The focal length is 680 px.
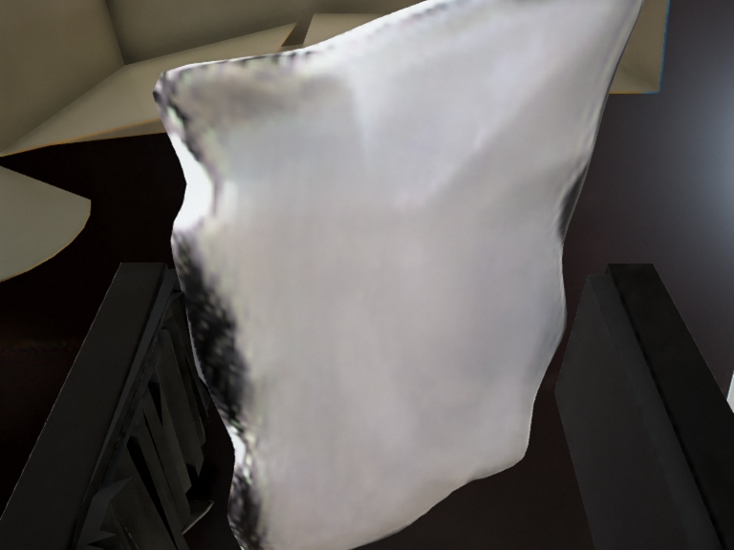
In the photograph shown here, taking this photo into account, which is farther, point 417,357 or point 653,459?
point 417,357

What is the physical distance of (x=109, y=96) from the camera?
0.149m

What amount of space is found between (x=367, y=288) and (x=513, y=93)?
33 millimetres

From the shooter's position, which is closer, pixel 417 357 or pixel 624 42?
pixel 624 42

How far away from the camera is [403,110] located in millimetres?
79

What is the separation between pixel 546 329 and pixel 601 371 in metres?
0.019

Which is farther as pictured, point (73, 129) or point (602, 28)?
point (73, 129)

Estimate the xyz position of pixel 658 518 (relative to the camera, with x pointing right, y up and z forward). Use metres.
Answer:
(0.031, -0.026, 0.073)

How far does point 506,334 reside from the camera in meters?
0.106

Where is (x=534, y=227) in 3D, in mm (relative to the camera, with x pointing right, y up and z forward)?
(24, 7, 95)

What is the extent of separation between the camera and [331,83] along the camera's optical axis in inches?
2.97

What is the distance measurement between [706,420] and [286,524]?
0.069m

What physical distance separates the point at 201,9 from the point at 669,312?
139 mm

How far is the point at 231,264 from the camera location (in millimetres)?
88

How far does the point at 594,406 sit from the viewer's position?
9.4 cm

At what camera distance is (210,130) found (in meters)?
0.077

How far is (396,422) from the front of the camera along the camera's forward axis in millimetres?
111
